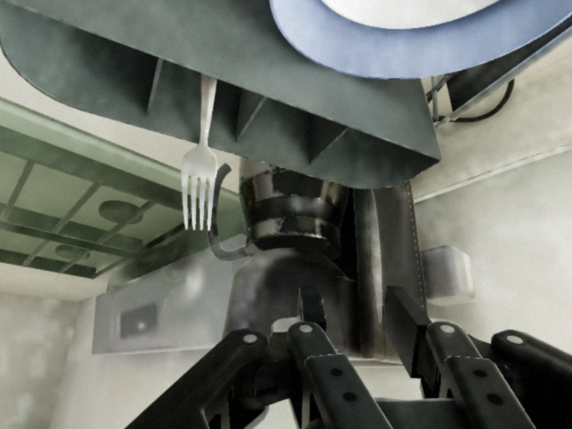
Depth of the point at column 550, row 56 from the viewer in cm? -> 40.0cm
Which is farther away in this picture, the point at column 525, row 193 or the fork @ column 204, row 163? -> the point at column 525, row 193
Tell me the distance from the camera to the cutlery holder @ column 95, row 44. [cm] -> 27.0cm
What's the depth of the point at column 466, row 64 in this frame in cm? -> 26.7cm
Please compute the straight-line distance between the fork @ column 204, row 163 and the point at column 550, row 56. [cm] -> 38.2cm
